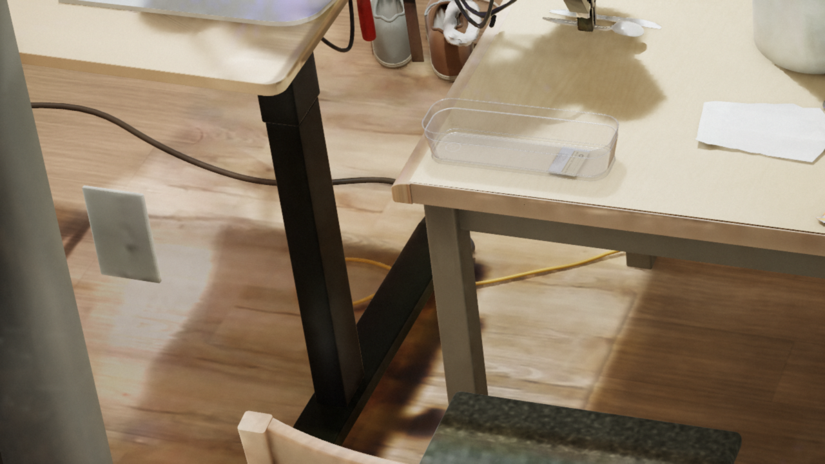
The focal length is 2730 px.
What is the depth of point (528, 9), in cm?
379.6
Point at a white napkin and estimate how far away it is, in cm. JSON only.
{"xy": [751, 124], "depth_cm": 351.5}
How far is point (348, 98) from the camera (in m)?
5.04
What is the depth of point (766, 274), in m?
4.49
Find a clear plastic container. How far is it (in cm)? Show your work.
Pixel: (457, 145)
Edge pixels: (422, 127), (615, 150)
Size in pixels = √((615 − 422)² + (150 − 127)²) = 194 px
Physical size ≈ 26.1 cm
Distance = focal length × physical size ÷ size in pixels = 2730 × 26.1 ÷ 194 = 367.3 cm
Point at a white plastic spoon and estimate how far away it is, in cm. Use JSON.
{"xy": [631, 29], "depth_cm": 367.3}
